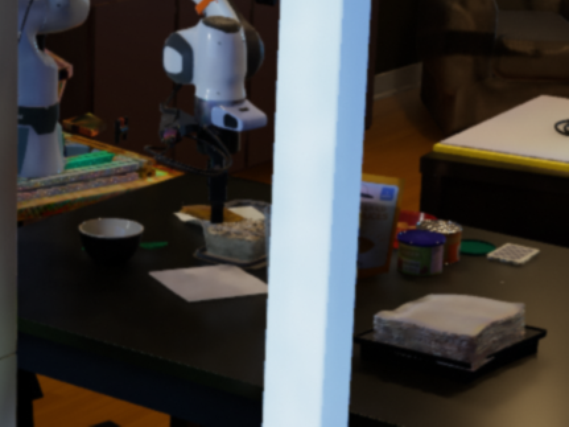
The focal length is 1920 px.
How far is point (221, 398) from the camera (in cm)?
295.4
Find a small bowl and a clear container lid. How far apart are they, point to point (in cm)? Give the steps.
Small bowl: pixel (120, 237), depth ≈ 334.9 cm
Clear container lid: pixel (210, 258), depth ≈ 344.3 cm
Gap in the image plane ≈ 16.1 cm
Depth gap = 344.3 - 334.9 = 9.4 cm
Total distance = sqrt(gap in the image plane^2 + depth gap^2) = sqrt(16.1^2 + 9.4^2) = 18.6 cm
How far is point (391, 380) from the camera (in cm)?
290.8
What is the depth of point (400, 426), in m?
2.734
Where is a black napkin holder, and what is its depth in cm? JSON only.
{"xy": [510, 354], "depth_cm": 298.6}
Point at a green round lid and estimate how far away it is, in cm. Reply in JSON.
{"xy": [478, 250], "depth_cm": 355.7}
